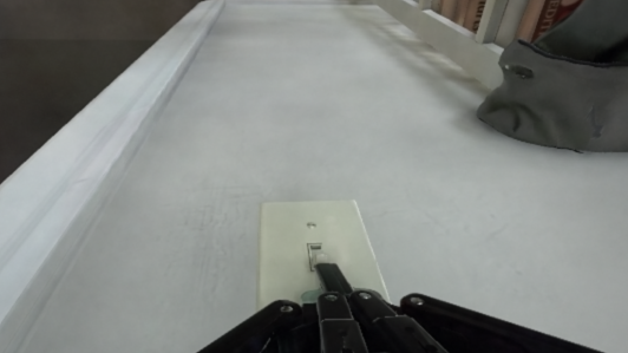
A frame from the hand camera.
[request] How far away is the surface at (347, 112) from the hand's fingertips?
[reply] 11 inches
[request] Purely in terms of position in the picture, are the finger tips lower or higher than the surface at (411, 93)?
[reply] lower
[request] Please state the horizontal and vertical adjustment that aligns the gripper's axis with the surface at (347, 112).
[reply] 3 inches right, 5 inches up
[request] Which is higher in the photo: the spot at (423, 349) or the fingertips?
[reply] the fingertips
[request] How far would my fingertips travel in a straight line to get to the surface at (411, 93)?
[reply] 15 inches
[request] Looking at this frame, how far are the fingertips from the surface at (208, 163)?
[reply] 7 inches
